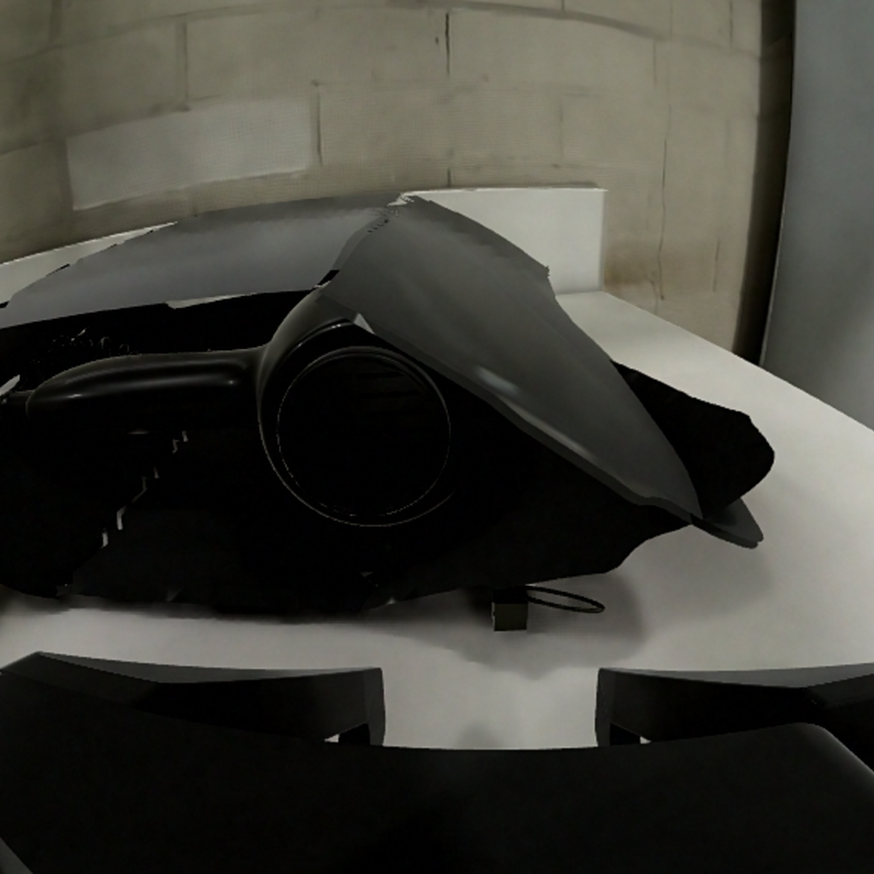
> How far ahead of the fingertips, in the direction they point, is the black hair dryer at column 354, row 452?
roughly 4.8 cm
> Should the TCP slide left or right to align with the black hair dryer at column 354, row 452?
left
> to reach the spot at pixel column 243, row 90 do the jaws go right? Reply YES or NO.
NO
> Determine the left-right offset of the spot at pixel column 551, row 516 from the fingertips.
1.7 cm to the right
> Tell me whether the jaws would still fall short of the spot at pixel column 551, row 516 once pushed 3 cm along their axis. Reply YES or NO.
YES
